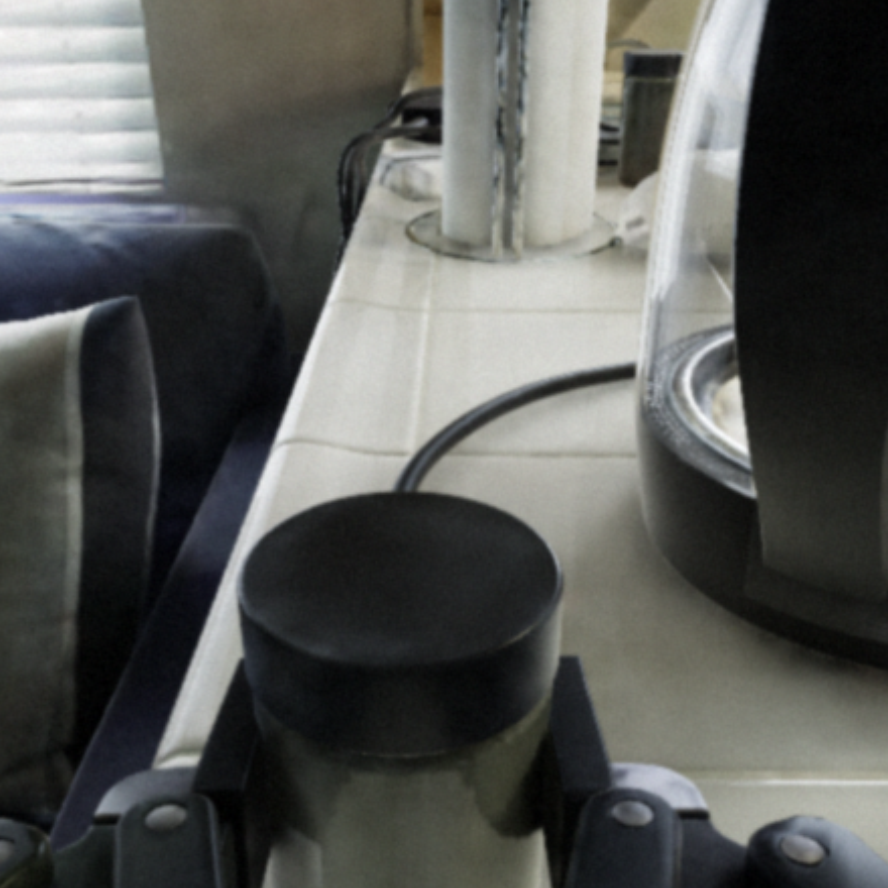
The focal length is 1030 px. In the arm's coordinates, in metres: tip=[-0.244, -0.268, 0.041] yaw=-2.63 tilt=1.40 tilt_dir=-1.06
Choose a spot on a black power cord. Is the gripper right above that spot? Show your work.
Black power cord: pixel (572, 380)
Going straight down, the gripper lands: below the image
Error right in the image: about 0.054 m
Error up in the image: about 0.238 m
Image right, in the arm's axes = (cos(yaw), sin(yaw)) = (cos(-2.63), sin(-2.63)) = (-0.872, -0.490)
Image up, in the arm's axes = (-sin(yaw), cos(yaw)) = (0.490, -0.872)
Move = error right * image right + error up * image up = 0.054 * (-0.872, -0.490) + 0.238 * (0.490, -0.872) = (0.070, -0.234) m
Target = tip + move = (-0.244, -0.268) + (0.070, -0.234) = (-0.174, -0.502) m
Distance to move = sqrt(0.070^2 + (-0.234)^2) = 0.244 m
Lined up (within 0.02 m)? 0.244 >= 0.02, so no
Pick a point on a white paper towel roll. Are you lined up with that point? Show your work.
White paper towel roll: pixel (523, 164)
Going straight down, the gripper lands: below the image
Error right in the image: about 0.045 m
Error up in the image: about 0.425 m
Image right, in the arm's axes = (cos(yaw), sin(yaw)) = (cos(-2.63), sin(-2.63)) = (-0.872, -0.490)
Image up, in the arm's axes = (-sin(yaw), cos(yaw)) = (0.490, -0.872)
Move = error right * image right + error up * image up = 0.045 * (-0.872, -0.490) + 0.425 * (0.490, -0.872) = (0.169, -0.393) m
Target = tip + move = (-0.244, -0.268) + (0.169, -0.393) = (-0.075, -0.661) m
Distance to move = sqrt(0.169^2 + (-0.393)^2) = 0.428 m
Lined up (within 0.02 m)? 0.428 >= 0.02, so no
